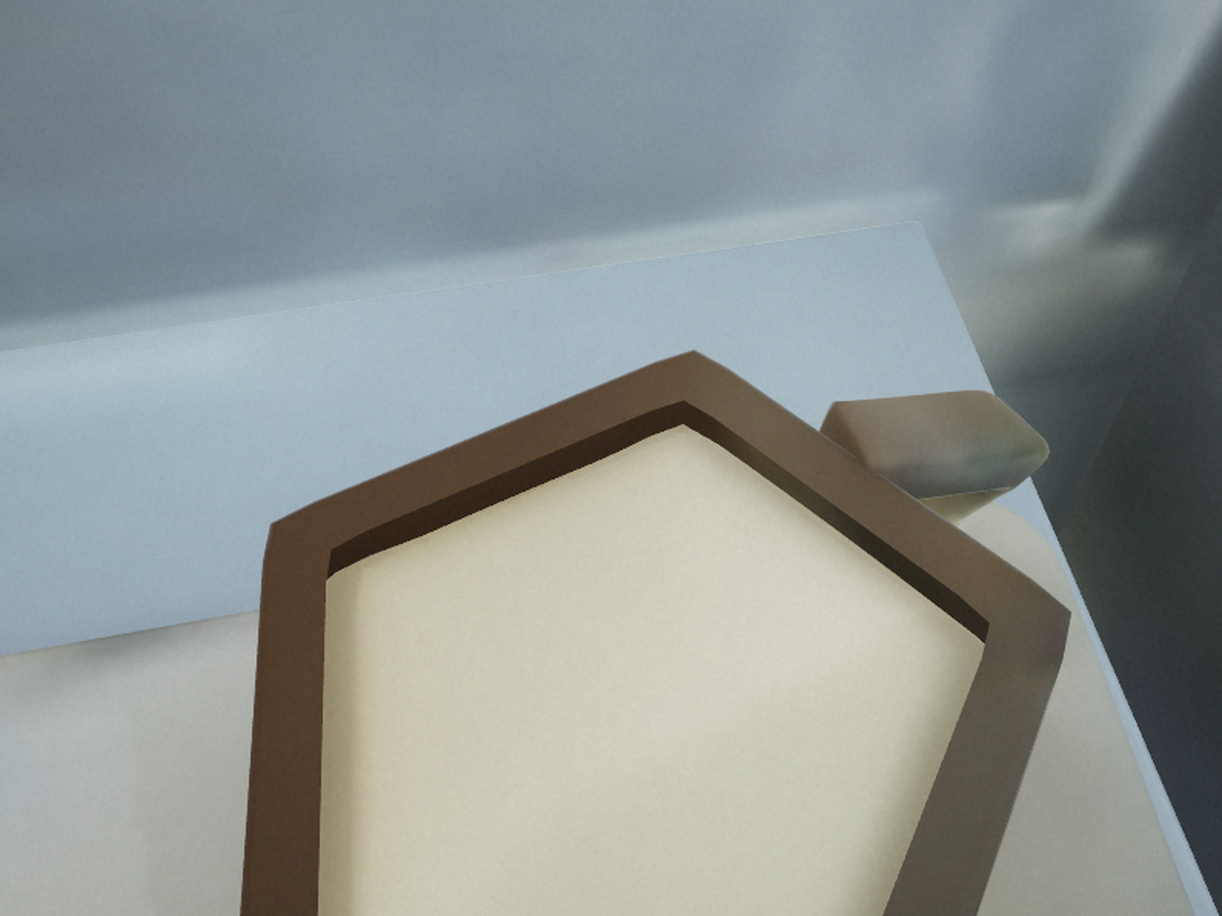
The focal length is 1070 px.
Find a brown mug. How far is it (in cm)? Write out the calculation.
Location: (618, 715)
Edges: (253, 705), (1031, 755)
Apparent size = sqrt((1031 - 253)**2 + (755 - 705)**2) = 780 px
True size ~ 8.3 cm
Depth = focal length * true size / apparent size = 1070 * 8.3 / 780 = 11.4 cm
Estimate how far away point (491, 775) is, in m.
0.116
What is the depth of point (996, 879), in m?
0.172
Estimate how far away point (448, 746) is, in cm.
11.8
